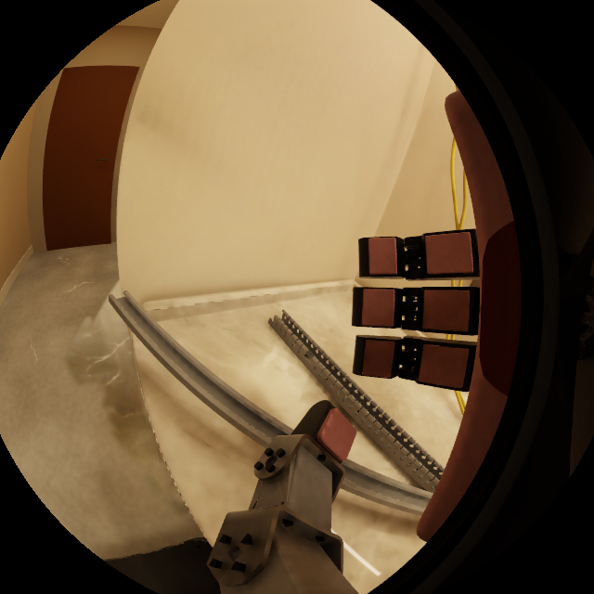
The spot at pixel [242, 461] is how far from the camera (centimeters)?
15.7cm, roughly.

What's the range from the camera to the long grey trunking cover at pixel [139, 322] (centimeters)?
About 17.7cm.

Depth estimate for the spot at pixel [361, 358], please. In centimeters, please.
About 13.8cm from the camera.

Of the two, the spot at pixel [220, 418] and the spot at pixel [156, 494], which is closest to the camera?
The spot at pixel [220, 418] sits closer.

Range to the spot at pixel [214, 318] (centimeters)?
Roughly 30.7cm from the viewpoint.

